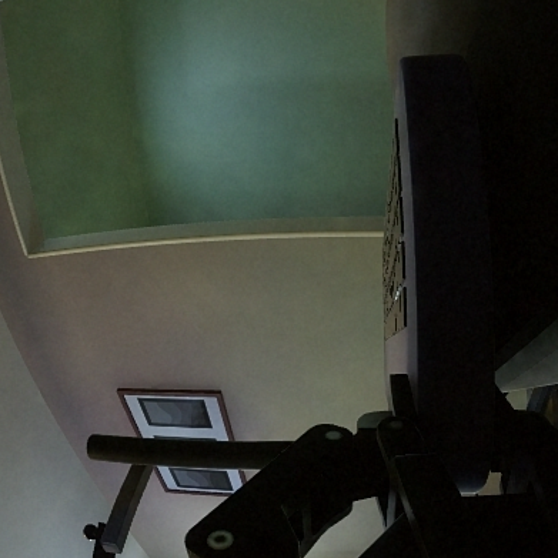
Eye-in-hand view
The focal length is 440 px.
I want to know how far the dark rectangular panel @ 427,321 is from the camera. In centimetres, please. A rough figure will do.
13cm or so.
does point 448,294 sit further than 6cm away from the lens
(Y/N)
Y
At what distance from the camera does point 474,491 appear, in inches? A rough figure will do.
Maybe 5in.
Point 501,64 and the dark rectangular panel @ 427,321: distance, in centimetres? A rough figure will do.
approx 10cm
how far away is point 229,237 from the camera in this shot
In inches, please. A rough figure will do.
Close to 47in.
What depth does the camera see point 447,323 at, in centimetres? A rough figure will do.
It's roughly 12cm from the lens.
